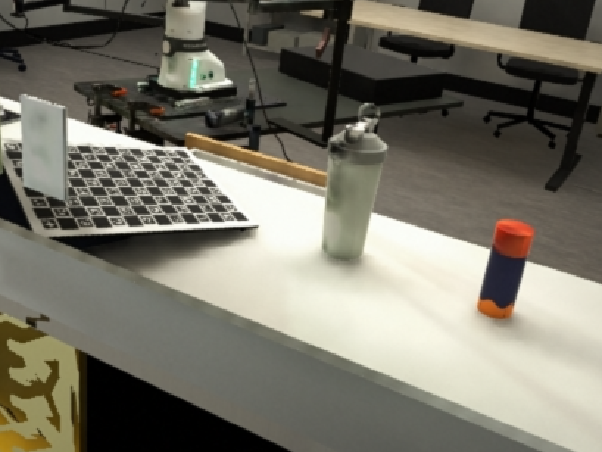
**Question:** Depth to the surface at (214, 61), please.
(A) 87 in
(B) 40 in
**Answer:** A

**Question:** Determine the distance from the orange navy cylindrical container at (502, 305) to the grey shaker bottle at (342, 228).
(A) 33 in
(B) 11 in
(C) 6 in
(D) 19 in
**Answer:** B

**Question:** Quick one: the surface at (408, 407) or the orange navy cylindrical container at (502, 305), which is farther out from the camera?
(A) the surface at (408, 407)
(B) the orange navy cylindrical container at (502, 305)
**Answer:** B

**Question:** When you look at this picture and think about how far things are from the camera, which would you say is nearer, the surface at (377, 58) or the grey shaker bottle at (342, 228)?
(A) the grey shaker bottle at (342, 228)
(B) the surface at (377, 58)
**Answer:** A

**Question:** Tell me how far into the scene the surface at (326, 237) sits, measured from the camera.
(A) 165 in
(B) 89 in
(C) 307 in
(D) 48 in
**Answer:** D

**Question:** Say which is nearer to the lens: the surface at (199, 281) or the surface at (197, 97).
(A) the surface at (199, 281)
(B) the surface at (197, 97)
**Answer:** A

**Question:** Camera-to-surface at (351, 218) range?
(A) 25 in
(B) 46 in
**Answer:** B

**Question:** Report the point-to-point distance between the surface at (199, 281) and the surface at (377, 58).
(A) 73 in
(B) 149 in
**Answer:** A

